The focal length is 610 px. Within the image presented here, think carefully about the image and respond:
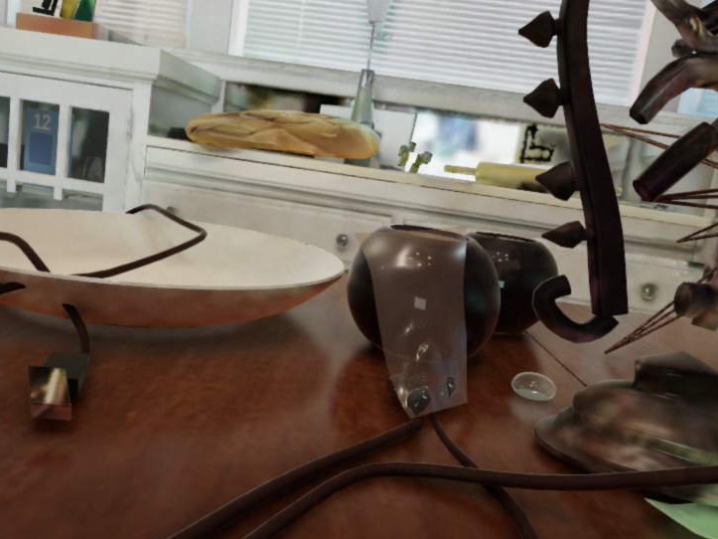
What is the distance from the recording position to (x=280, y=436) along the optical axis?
19.2 cm

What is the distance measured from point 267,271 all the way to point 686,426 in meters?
0.260

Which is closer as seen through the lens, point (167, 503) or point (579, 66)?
point (167, 503)

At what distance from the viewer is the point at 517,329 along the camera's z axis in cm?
36.1

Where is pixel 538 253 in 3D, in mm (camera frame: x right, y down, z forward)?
(103, -9, 352)

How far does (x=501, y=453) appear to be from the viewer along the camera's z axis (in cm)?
20.2

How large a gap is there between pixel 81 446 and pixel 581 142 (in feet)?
0.573

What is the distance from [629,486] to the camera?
0.151 m

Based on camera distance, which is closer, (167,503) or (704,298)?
(167,503)

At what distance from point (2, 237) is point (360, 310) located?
0.512 feet

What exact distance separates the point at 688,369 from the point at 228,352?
0.575 ft

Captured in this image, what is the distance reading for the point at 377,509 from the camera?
0.158 m

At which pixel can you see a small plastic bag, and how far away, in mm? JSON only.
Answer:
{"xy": [422, 312], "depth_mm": 231}

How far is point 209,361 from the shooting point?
249 mm

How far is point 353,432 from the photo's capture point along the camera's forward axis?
0.202 metres

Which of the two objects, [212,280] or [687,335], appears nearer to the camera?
[212,280]

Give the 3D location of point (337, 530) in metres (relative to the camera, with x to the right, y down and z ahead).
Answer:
(-0.005, 0.062, 0.147)

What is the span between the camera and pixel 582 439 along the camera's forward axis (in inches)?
7.91

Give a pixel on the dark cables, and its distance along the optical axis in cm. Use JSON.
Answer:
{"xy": [198, 531], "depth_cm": 13.3}
